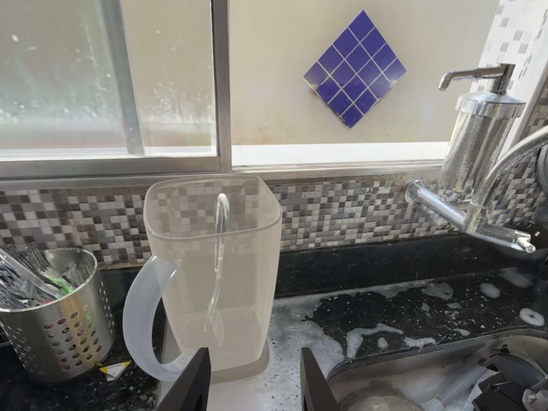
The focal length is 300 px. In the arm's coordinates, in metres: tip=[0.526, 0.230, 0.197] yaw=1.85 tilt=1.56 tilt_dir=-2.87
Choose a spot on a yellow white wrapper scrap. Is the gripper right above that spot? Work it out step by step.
Yellow white wrapper scrap: at (117, 370)
Where the gripper would land: below the image
Error right in the image ≈ -0.187 m
Error up in the image ≈ 0.175 m
Image right, in the arm's axes = (cos(yaw), sin(yaw)) = (cos(1.85), sin(1.85)) = (-0.276, 0.961)
Image up, in the arm's axes = (-sin(yaw), cos(yaw)) = (-0.961, -0.276)
Move = error right × image right + error up × image up = -0.187 × (-0.276, 0.961) + 0.175 × (-0.961, -0.276) = (-0.117, -0.228) m
Target = tip + move = (0.526, 0.230) + (-0.117, -0.228) = (0.409, 0.002) m
Distance to move = √((-0.117)² + (-0.228)²) = 0.256 m
Lined up (within 0.02 m)? 0.256 ≥ 0.02, so no
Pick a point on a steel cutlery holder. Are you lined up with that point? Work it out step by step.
Steel cutlery holder: at (55, 354)
Where the gripper would land: below the image
Error right in the image ≈ -0.244 m
Error up in the image ≈ 0.159 m
Image right, in the arm's axes = (cos(yaw), sin(yaw)) = (cos(1.85), sin(1.85)) = (-0.276, 0.961)
Image up, in the arm's axes = (-sin(yaw), cos(yaw)) = (-0.961, -0.276)
Move = error right × image right + error up × image up = -0.244 × (-0.276, 0.961) + 0.159 × (-0.961, -0.276) = (-0.085, -0.278) m
Target = tip + move = (0.526, 0.230) + (-0.085, -0.278) = (0.441, -0.048) m
Distance to move = √((-0.085)² + (-0.278)²) = 0.291 m
Lined up (within 0.02 m)? 0.291 ≥ 0.02, so no
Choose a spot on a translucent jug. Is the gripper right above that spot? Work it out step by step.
Translucent jug: at (224, 284)
Where the gripper would land: below the image
Error right in the image ≈ -0.039 m
Error up in the image ≈ 0.166 m
Image right, in the arm's axes = (cos(yaw), sin(yaw)) = (cos(1.85), sin(1.85)) = (-0.276, 0.961)
Image up, in the arm's axes = (-sin(yaw), cos(yaw)) = (-0.961, -0.276)
Move = error right × image right + error up × image up = -0.039 × (-0.276, 0.961) + 0.166 × (-0.961, -0.276) = (-0.149, -0.083) m
Target = tip + move = (0.526, 0.230) + (-0.149, -0.083) = (0.377, 0.147) m
Distance to move = √((-0.149)² + (-0.083)²) = 0.171 m
Lined up (within 0.02 m)? 0.171 ≥ 0.02, so no
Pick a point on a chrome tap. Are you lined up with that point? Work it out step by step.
Chrome tap: at (478, 147)
Where the gripper would land: below the image
Error right in the image ≈ 0.277 m
Error up in the image ≈ 0.307 m
Image right, in the arm's axes = (cos(yaw), sin(yaw)) = (cos(1.85), sin(1.85)) = (-0.276, 0.961)
Image up, in the arm's axes = (-sin(yaw), cos(yaw)) = (-0.961, -0.276)
Move = error right × image right + error up × image up = 0.277 × (-0.276, 0.961) + 0.307 × (-0.961, -0.276) = (-0.371, 0.181) m
Target = tip + move = (0.526, 0.230) + (-0.371, 0.181) = (0.155, 0.411) m
Distance to move = √((-0.371)² + 0.181²) = 0.413 m
Lined up (within 0.02 m)? 0.413 ≥ 0.02, so no
